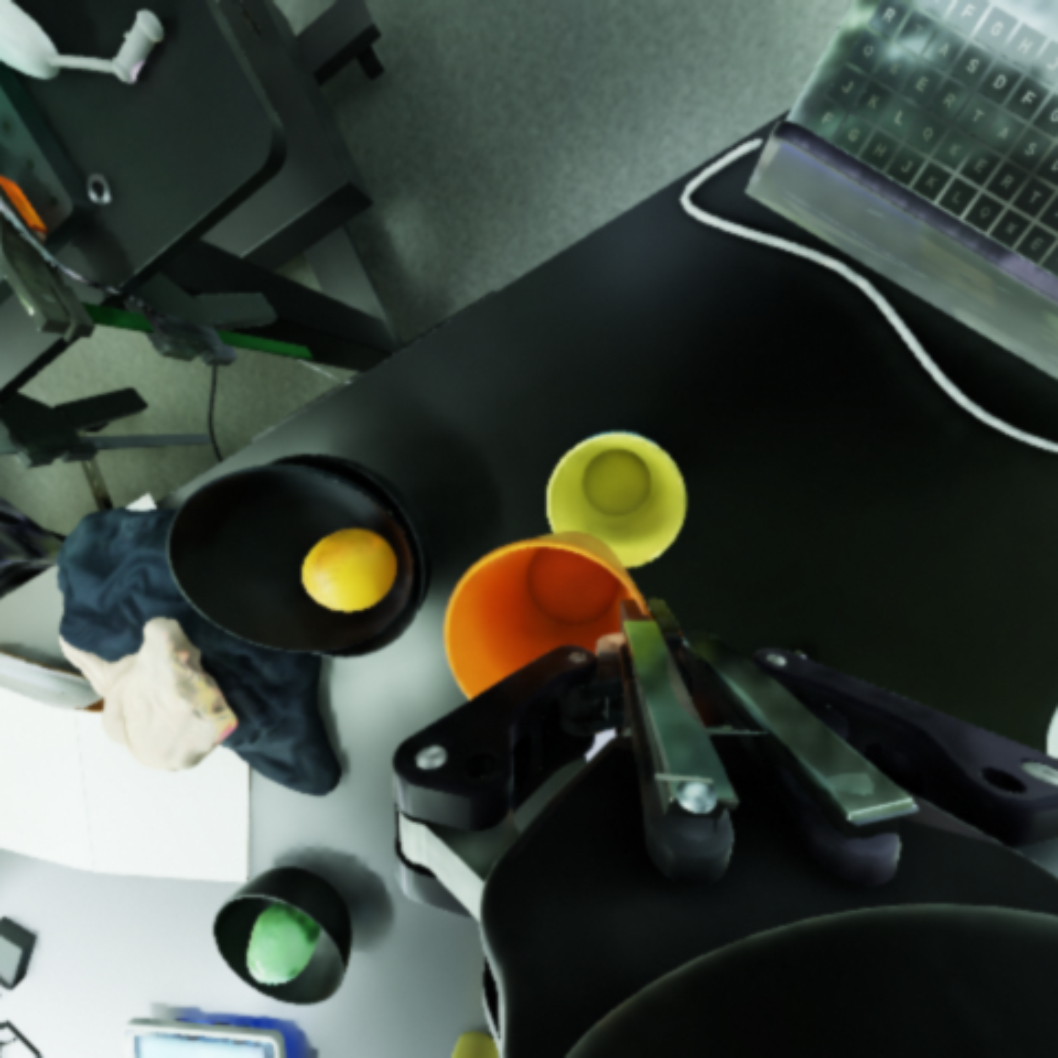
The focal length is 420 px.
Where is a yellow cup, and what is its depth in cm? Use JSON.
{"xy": [622, 477], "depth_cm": 30.9}
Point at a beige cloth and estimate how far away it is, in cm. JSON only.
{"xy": [173, 735], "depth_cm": 35.3}
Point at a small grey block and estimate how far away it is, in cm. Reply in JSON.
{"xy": [3, 959], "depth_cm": 63.8}
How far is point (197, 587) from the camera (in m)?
0.315
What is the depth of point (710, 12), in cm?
81.7
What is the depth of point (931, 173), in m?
0.259
